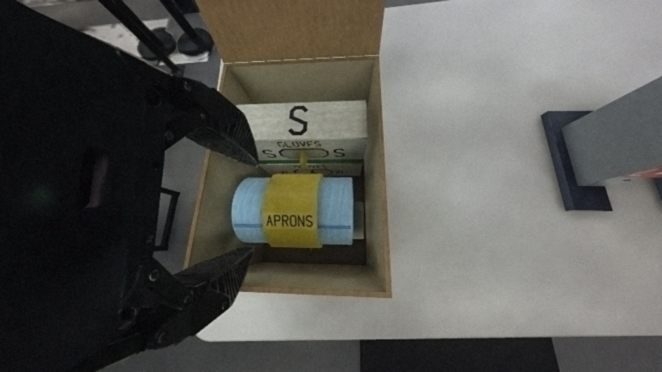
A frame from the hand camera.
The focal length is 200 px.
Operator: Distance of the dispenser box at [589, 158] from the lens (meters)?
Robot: roughly 0.268 meters
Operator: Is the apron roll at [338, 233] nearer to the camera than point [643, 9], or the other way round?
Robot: the apron roll at [338, 233]
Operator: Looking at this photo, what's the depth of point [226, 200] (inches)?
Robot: roughly 8.2 inches
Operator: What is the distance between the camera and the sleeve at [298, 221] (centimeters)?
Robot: roughly 16.9 centimeters
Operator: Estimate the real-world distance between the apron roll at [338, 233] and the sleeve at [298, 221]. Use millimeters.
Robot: roughly 37 millimeters
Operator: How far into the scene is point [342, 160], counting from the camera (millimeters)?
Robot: roughly 246 millimeters
